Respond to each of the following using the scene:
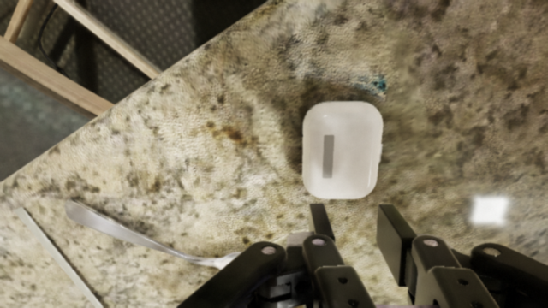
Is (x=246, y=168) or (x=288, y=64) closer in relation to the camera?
(x=288, y=64)

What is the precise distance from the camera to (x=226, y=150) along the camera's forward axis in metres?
0.208

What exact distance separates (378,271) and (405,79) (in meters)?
0.141

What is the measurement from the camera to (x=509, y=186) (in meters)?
0.209

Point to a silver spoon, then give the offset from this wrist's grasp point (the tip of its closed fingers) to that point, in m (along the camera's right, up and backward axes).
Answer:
[110,227], offset (-0.150, -0.016, -0.059)

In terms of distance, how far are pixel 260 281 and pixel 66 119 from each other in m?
0.629

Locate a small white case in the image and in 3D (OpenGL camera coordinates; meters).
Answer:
(333, 148), at (0.033, 0.003, -0.181)

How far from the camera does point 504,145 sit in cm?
19.8

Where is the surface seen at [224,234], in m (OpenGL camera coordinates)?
(-0.035, -0.058, -0.235)

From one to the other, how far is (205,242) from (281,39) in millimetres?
150

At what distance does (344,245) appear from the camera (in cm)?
23.4

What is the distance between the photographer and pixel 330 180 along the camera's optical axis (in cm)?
18.9

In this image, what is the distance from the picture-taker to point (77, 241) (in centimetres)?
24.4

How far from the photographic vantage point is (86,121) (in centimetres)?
61.1

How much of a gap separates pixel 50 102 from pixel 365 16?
0.612m

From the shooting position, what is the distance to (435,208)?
218mm

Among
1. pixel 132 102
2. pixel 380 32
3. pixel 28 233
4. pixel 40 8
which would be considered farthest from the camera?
pixel 40 8

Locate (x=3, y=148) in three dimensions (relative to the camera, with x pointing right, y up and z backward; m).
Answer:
(-0.504, 0.010, -0.612)

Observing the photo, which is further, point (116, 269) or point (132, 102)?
point (116, 269)

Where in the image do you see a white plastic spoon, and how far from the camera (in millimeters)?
[31,224], 236 millimeters
